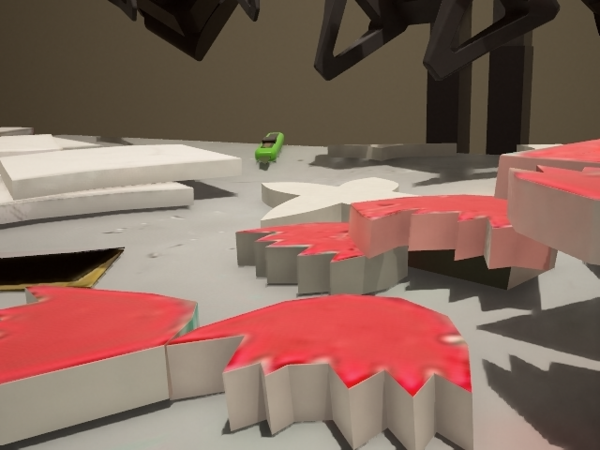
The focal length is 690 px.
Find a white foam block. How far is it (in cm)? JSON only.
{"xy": [37, 175], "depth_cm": 31.4}
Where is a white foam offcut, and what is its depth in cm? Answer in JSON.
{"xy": [391, 149], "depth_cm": 49.7}
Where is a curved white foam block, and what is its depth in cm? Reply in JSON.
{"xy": [87, 197], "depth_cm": 31.8}
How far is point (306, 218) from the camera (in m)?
0.279
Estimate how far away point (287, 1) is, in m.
2.047
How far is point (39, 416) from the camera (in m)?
0.126
